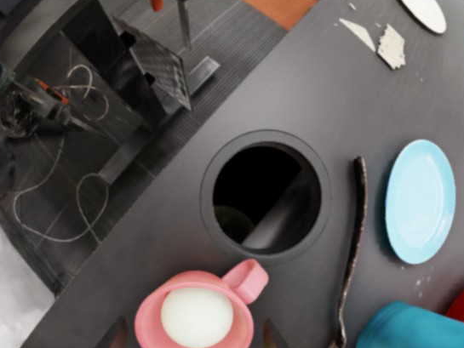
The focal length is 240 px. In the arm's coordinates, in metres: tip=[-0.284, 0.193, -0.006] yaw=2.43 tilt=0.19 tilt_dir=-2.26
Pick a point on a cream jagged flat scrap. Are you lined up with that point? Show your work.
Cream jagged flat scrap: at (390, 49)
Going straight down, the gripper lands at: (196, 304)
Offset right in the image ≈ 0.172 m
Offset up in the image ≈ 0.189 m
Image right, in the arm's axes = (cos(yaw), sin(yaw)) = (cos(2.43), sin(2.43)) = (-0.757, 0.653)
Image up, in the arm's axes = (-sin(yaw), cos(yaw)) = (-0.653, -0.757)
Move = offset right * image right + offset up * image up = 0.172 * (-0.757, 0.653) + 0.189 * (-0.653, -0.757) = (-0.254, -0.031) m
Target = tip + move = (-0.284, 0.193) + (-0.254, -0.031) = (-0.538, 0.162) m
Length of the move = sqrt((-0.254)^2 + (-0.031)^2) = 0.256 m
Lined up (within 0.02 m)? 0.256 >= 0.02, so no
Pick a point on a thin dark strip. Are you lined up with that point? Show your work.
Thin dark strip: at (338, 339)
Going straight down, the gripper lands at: (196, 304)
Offset right in the image ≈ 0.104 m
Offset up in the image ≈ -0.042 m
Image right, in the arm's axes = (cos(yaw), sin(yaw)) = (cos(2.43), sin(2.43)) = (-0.757, 0.653)
Image up, in the arm's axes = (-sin(yaw), cos(yaw)) = (-0.653, -0.757)
Move = offset right * image right + offset up * image up = 0.104 * (-0.757, 0.653) + (-0.042) * (-0.653, -0.757) = (-0.051, 0.100) m
Target = tip + move = (-0.284, 0.193) + (-0.051, 0.100) = (-0.335, 0.293) m
Length of the move = sqrt((-0.051)^2 + 0.100^2) = 0.112 m
Lined up (within 0.02 m)? 0.112 >= 0.02, so no
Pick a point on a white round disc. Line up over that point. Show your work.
White round disc: at (429, 6)
Going straight down, the gripper lands at: (196, 304)
Offset right in the image ≈ 0.290 m
Offset up in the image ≈ 0.285 m
Image right, in the arm's axes = (cos(yaw), sin(yaw)) = (cos(2.43), sin(2.43)) = (-0.757, 0.653)
Image up, in the arm's axes = (-sin(yaw), cos(yaw)) = (-0.653, -0.757)
Move = offset right * image right + offset up * image up = 0.290 * (-0.757, 0.653) + 0.285 * (-0.653, -0.757) = (-0.406, -0.026) m
Target = tip + move = (-0.284, 0.193) + (-0.406, -0.026) = (-0.690, 0.167) m
Length of the move = sqrt((-0.406)^2 + (-0.026)^2) = 0.407 m
Lined up before moving (within 0.02 m)? 0.407 >= 0.02, so no
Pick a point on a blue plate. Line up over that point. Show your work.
Blue plate: at (429, 191)
Going straight down, the gripper lands at: (196, 304)
Offset right in the image ≈ 0.194 m
Offset up in the image ≈ 0.064 m
Image right, in the arm's axes = (cos(yaw), sin(yaw)) = (cos(2.43), sin(2.43)) = (-0.757, 0.653)
Image up, in the arm's axes = (-sin(yaw), cos(yaw)) = (-0.653, -0.757)
Move = offset right * image right + offset up * image up = 0.194 * (-0.757, 0.653) + 0.064 * (-0.653, -0.757) = (-0.189, 0.078) m
Target = tip + move = (-0.284, 0.193) + (-0.189, 0.078) = (-0.473, 0.271) m
Length of the move = sqrt((-0.189)^2 + 0.078^2) = 0.204 m
Lined up before moving (within 0.02 m)? 0.204 >= 0.02, so no
